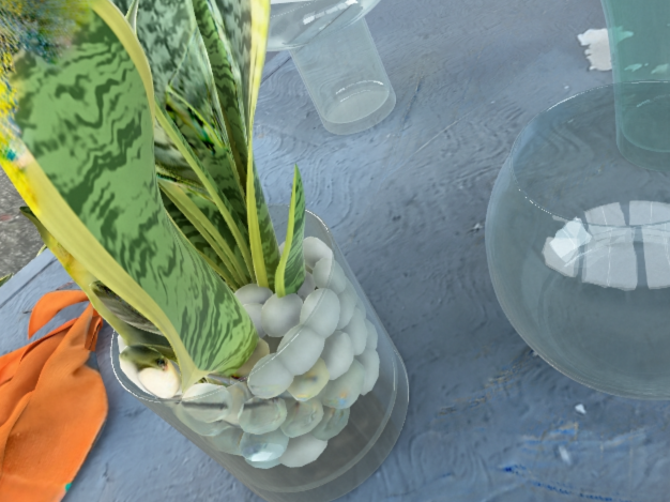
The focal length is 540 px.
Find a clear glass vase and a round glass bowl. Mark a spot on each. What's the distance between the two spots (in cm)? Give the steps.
Clear glass vase: pixel (352, 399), depth ≈ 29.8 cm
Round glass bowl: pixel (659, 245), depth ≈ 22.5 cm
Gap in the image plane ≈ 16.0 cm
Depth gap = 29.8 − 22.5 = 7.3 cm
Distance = √(gap in the image plane² + depth gap²) = √(16.0² + 7.3²) = 17.6 cm
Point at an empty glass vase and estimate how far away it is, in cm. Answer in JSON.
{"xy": [353, 101], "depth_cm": 61.3}
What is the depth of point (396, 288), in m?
0.44
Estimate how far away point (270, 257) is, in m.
0.31
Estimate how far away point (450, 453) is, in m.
0.33
